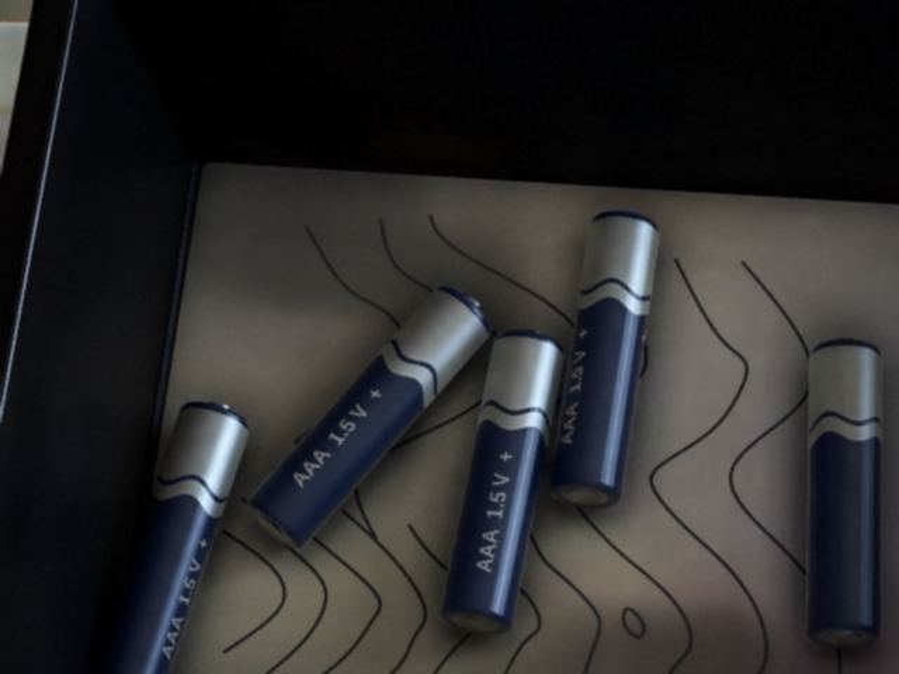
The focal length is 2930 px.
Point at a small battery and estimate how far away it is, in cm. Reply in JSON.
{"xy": [186, 464], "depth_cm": 41.1}
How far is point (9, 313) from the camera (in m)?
0.384
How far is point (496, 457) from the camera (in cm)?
40.9
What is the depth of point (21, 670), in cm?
38.2
